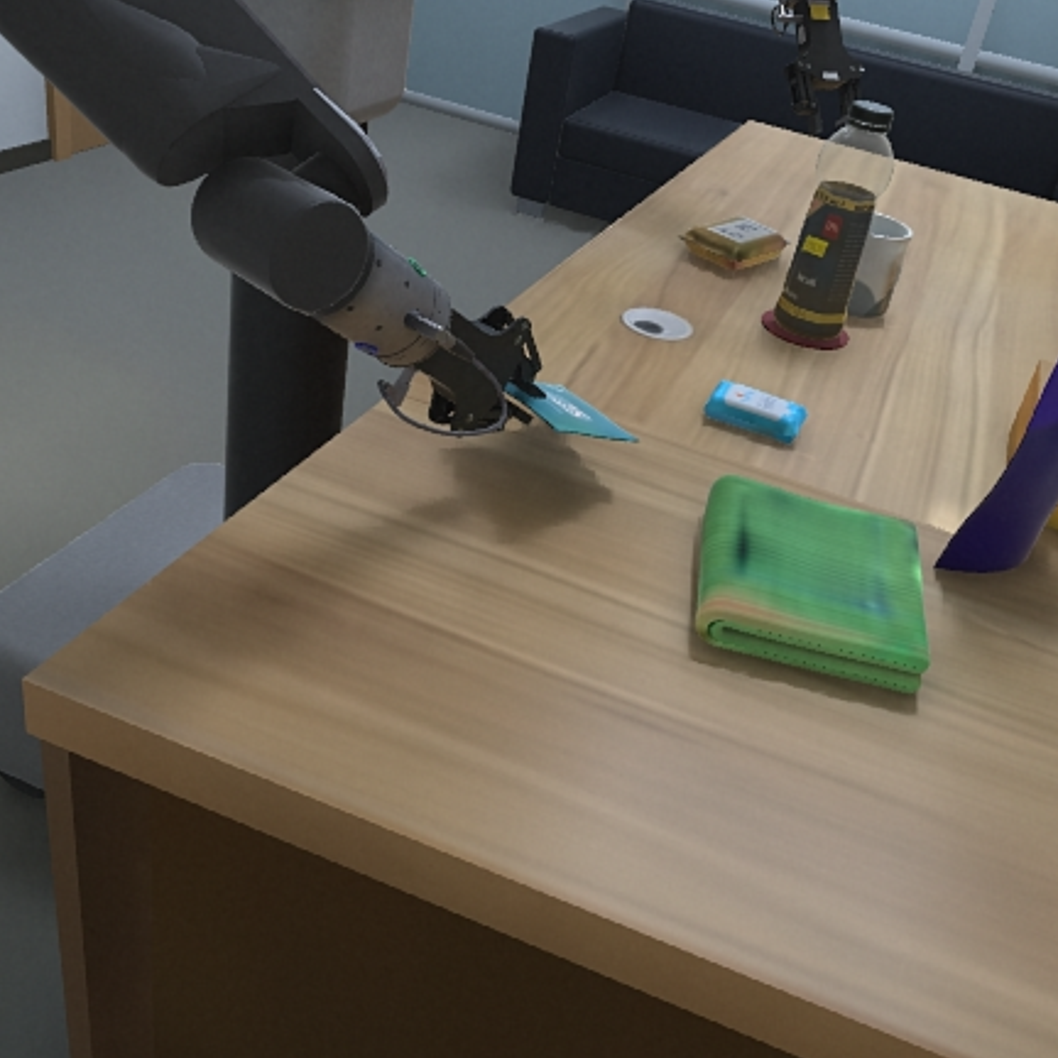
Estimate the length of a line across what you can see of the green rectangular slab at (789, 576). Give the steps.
Actual size ≈ 14.4 cm
Opposite edges: (700, 554), (922, 610)
Apparent size = √((922 - 700)² + (610 - 554)²) = 229 px
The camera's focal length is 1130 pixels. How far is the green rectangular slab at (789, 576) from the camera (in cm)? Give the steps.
Distance = focal length × actual size / apparent size = 1130 × 14.4 / 229 = 71.1 cm
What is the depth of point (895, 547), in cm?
77.7
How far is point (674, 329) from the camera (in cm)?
110.3
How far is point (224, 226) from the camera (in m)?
0.553
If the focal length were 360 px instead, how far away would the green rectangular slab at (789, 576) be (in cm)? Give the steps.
Distance = focal length × actual size / apparent size = 360 × 14.4 / 229 = 22.6 cm
